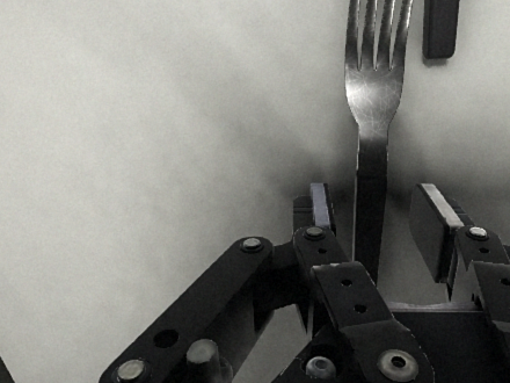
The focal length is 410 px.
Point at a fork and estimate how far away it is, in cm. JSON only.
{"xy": [365, 98], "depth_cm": 14.9}
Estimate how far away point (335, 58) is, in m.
0.147
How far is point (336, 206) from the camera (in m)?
0.171
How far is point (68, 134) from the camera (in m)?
0.159
